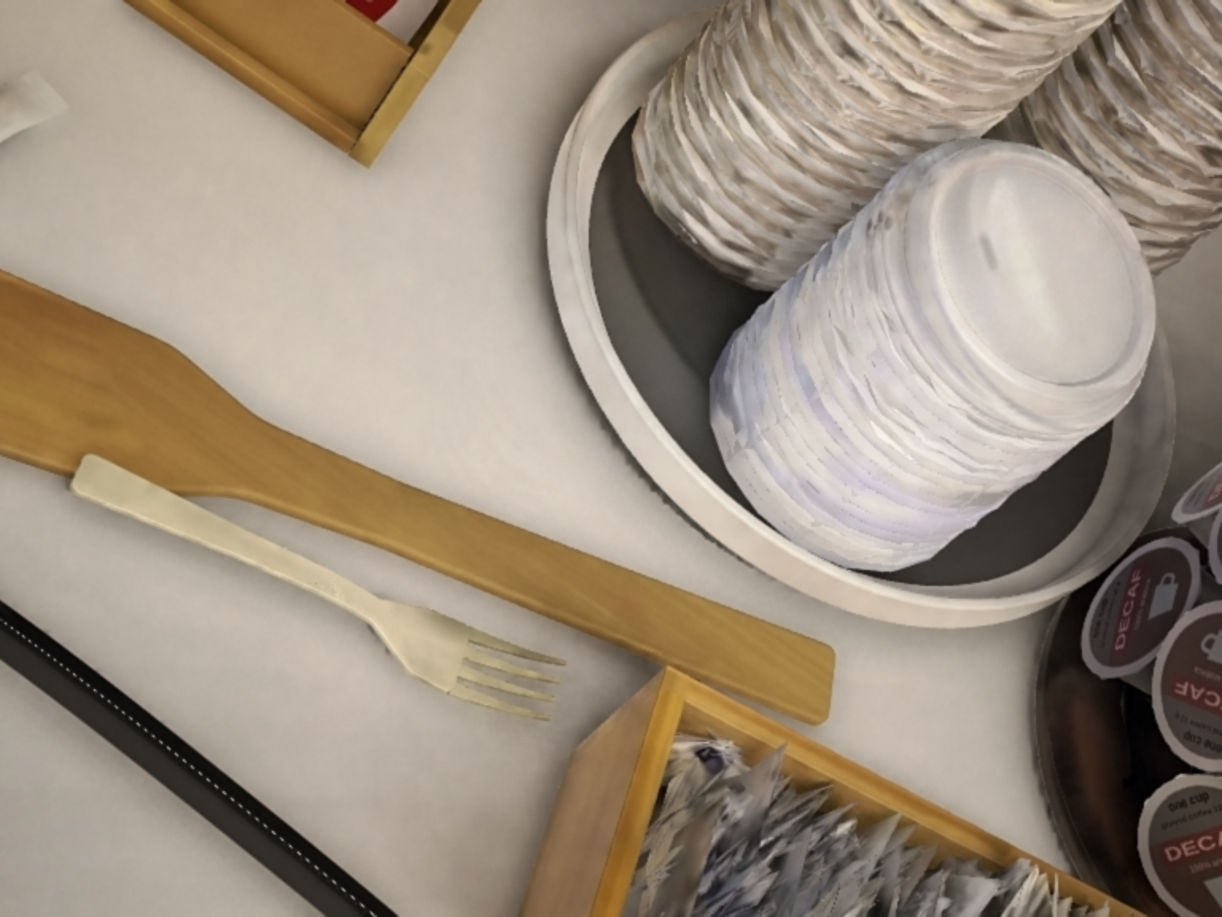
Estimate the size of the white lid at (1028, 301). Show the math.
True span: about 9.4 cm
Edge pixels: (928, 151), (1108, 421)
Apparent span = sqrt((1108 - 928)^2 + (421 - 151)^2) = 324 px
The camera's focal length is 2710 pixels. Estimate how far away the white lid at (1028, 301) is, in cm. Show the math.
Depth = focal length * true span / apparent span = 2710 * 9.4 / 324 = 78.6 cm
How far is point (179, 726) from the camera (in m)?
0.728
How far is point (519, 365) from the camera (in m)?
0.840
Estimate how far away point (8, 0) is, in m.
0.820
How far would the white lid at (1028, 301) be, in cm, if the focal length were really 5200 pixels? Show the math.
Depth = focal length * true span / apparent span = 5200 * 9.4 / 324 = 150.9 cm
